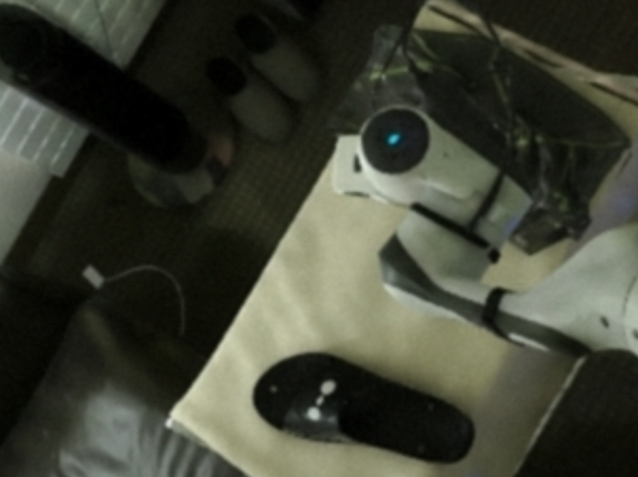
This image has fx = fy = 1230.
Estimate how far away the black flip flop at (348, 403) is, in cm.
165.5
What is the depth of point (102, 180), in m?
3.084
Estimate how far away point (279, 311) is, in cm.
173.3
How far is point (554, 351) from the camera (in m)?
1.093
